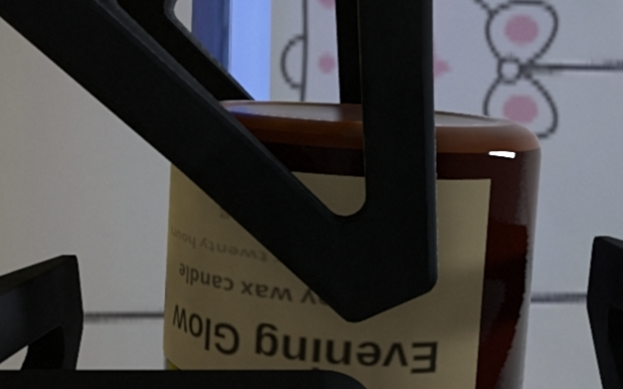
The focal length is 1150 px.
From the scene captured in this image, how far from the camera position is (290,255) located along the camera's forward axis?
163 millimetres

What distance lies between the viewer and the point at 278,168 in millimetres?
159

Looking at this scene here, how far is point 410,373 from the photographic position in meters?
0.171

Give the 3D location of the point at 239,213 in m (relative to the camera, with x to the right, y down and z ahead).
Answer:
(-0.010, 0.003, 0.161)

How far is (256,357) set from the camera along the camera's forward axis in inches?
6.83

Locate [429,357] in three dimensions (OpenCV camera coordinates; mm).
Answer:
(18, 24, 172)

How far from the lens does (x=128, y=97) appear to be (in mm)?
152

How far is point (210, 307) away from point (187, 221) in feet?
0.047

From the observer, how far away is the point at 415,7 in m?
0.152

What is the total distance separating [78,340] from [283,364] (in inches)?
1.81

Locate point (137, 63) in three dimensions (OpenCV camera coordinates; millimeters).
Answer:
(-23, -17, 150)

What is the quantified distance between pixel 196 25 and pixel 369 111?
0.678ft

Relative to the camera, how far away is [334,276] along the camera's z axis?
0.164 meters

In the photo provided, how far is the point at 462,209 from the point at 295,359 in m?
0.033

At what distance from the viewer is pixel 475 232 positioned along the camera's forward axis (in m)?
0.173

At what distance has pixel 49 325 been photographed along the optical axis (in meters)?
0.181
